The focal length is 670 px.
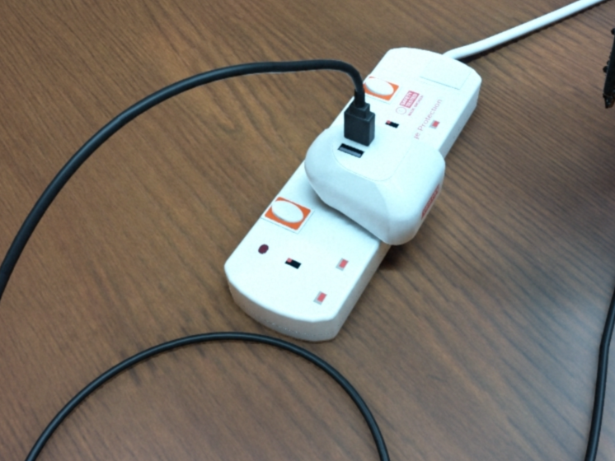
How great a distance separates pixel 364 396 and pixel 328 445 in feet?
0.093

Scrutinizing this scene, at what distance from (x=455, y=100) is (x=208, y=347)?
199 millimetres

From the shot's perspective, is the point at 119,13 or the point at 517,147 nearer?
the point at 517,147

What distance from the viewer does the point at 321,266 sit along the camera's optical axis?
325 millimetres

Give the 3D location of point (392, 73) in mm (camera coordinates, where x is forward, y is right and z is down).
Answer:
(407, 51, -95)

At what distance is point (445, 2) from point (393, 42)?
0.194 feet

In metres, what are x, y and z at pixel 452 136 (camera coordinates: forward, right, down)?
(0.387, 0.084, -0.055)

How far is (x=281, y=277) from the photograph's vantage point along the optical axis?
0.322 metres

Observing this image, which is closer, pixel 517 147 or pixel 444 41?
pixel 517 147

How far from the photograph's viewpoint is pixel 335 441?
298 millimetres

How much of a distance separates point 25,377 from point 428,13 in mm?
354

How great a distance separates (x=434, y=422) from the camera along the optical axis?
0.988 ft

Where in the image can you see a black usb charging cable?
[260,66]

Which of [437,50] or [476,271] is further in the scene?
[437,50]

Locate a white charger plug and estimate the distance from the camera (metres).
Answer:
[368,178], 0.310 metres

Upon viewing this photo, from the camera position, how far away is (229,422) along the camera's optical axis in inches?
12.04

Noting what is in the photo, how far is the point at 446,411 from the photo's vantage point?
0.998 feet

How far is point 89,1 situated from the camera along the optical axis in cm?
50.9

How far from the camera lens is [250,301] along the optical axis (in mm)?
321
